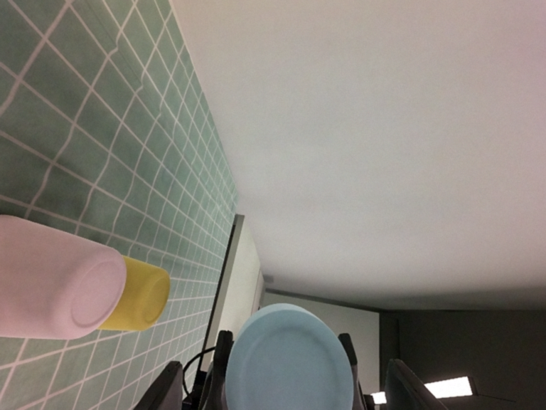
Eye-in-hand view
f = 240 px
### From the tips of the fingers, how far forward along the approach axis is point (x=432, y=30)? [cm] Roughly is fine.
26 cm

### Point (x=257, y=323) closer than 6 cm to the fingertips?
yes

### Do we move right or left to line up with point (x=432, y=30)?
right

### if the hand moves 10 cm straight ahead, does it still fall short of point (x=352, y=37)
yes

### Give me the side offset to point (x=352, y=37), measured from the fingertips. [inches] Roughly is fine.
4 in right

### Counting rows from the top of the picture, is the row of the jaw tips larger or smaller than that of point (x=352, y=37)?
larger

